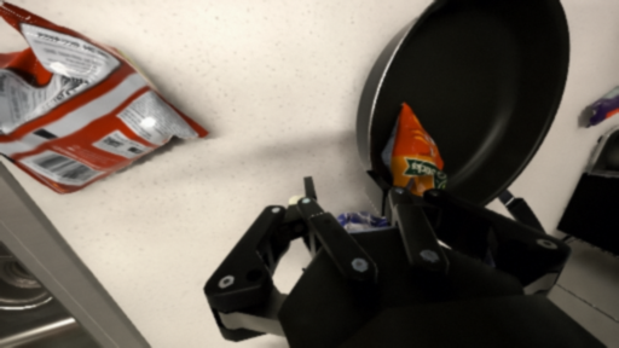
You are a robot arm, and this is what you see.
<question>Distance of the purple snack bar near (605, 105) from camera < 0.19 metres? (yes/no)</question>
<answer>No.</answer>
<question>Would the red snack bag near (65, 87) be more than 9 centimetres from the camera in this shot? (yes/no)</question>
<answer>Yes.</answer>
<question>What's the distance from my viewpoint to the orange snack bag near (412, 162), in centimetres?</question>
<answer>About 22.7 centimetres.</answer>
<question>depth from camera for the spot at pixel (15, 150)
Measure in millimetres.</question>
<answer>About 151 millimetres.</answer>
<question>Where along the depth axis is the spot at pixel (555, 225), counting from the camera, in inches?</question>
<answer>About 19.9 inches.</answer>
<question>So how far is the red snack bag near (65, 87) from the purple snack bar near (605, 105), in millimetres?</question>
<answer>About 724 millimetres.</answer>
